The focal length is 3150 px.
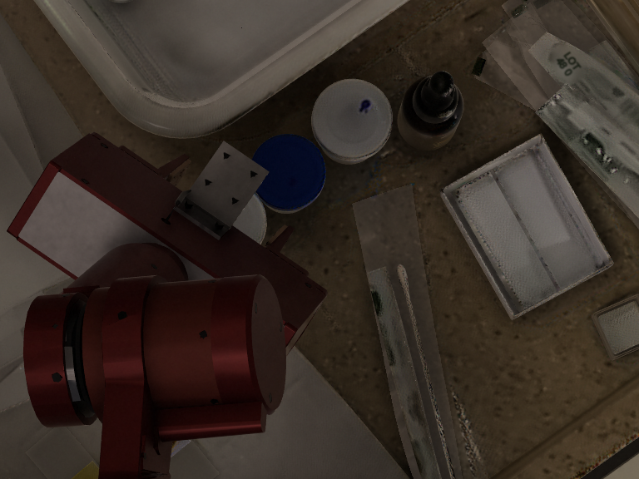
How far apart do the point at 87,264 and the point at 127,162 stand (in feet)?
0.236

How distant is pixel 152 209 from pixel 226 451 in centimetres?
22.1

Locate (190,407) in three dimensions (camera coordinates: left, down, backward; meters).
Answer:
(0.054, 0.071, -1.317)

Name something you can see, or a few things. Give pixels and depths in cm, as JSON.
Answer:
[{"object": "small white open box", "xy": [545, 225], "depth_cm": 169.9}, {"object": "swab", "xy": [405, 285], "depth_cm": 169.2}, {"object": "small square case", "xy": [621, 335], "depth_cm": 168.9}]

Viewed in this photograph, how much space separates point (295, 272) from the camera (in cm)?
154.1

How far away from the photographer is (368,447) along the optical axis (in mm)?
1683

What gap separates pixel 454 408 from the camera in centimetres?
168.9

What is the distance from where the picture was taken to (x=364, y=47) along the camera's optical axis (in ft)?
5.619

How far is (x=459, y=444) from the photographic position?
5.534 ft

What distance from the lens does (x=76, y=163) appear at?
4.918 feet

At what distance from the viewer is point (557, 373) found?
1693 mm

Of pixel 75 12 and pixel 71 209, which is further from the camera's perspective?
pixel 75 12

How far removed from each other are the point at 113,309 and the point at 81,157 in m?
0.204

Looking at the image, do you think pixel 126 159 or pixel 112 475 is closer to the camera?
pixel 112 475

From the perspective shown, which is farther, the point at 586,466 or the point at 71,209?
the point at 586,466

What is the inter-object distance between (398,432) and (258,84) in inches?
8.04

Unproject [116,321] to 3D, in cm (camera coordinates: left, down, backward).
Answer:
(8.5, 3.4, -131.5)

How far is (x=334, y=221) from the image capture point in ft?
5.578
